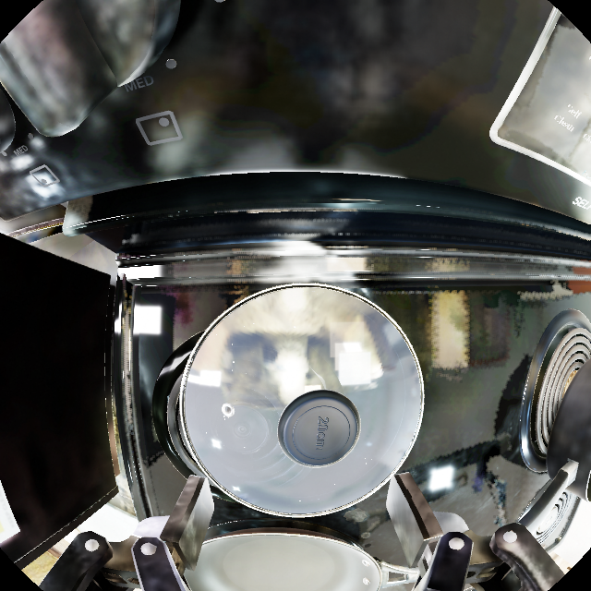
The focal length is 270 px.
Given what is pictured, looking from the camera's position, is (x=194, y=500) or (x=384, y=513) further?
(x=384, y=513)

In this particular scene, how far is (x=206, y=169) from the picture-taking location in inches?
3.75

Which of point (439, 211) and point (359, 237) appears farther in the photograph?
point (359, 237)

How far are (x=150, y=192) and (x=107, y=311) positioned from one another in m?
0.207

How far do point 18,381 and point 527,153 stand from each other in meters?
0.359

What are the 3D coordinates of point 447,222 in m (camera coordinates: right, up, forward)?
(0.126, 0.061, 0.192)

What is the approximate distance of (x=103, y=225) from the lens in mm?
157

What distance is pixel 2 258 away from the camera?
0.117m

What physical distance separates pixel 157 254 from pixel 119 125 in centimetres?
18.5

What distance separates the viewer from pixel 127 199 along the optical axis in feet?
0.511

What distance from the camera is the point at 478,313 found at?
243mm

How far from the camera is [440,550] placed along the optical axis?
0.044 m

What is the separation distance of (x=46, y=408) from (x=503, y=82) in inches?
14.38

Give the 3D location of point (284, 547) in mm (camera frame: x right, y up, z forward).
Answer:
(-11, -259, 189)

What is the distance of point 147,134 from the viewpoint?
7.4 cm

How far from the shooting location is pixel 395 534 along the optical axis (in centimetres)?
20.7

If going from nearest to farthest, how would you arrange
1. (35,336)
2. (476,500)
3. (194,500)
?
(194,500)
(35,336)
(476,500)
